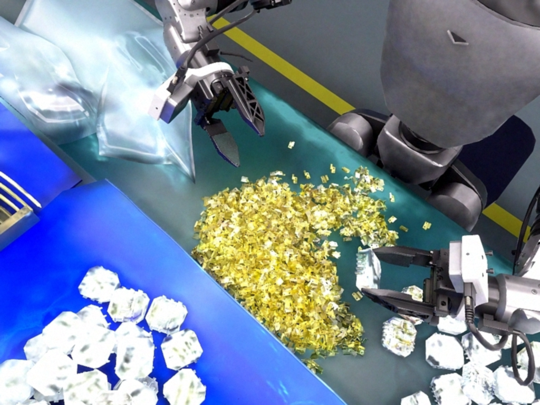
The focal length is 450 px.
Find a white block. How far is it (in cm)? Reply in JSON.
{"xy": [189, 388], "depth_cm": 54.5}
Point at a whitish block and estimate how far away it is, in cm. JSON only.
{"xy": [370, 263], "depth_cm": 50.9}
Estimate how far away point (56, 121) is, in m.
0.738
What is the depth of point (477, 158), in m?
1.066
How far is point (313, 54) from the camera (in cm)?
185.4
